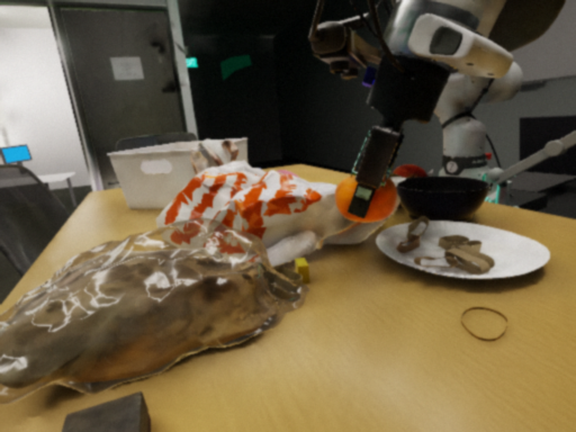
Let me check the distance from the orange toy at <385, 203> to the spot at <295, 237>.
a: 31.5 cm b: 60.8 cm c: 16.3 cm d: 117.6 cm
c
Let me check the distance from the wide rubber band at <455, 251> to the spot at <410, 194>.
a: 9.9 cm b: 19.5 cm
b
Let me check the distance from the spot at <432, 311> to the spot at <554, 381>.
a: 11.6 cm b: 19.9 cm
a
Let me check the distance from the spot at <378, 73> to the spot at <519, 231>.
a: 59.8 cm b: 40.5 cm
b
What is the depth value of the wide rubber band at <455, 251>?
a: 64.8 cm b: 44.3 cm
b
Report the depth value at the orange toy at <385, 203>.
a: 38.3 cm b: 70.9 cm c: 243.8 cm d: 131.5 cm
a
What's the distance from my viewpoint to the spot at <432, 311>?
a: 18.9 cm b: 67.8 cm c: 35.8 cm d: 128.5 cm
c
